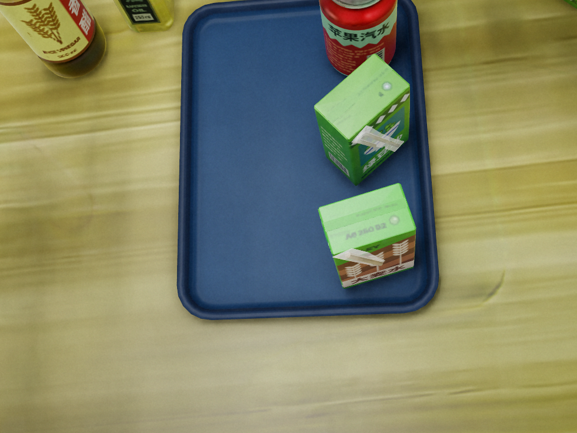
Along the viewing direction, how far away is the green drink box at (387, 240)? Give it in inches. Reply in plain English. The range from the camera to the green drink box at (387, 240) is 21.7 inches.
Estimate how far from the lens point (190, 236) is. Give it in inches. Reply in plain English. Point (190, 236) sits 26.4 inches from the camera.
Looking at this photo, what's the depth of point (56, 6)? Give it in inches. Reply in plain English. Point (56, 6) is at a depth of 25.1 inches.
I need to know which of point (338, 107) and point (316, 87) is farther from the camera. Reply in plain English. Measured from the camera, the farther of point (338, 107) and point (316, 87) is point (316, 87).
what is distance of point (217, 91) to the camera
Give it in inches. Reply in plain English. The camera sees point (217, 91) at a depth of 28.0 inches.
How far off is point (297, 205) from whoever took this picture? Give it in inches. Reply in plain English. The distance between the lens and point (297, 205) is 26.4 inches.
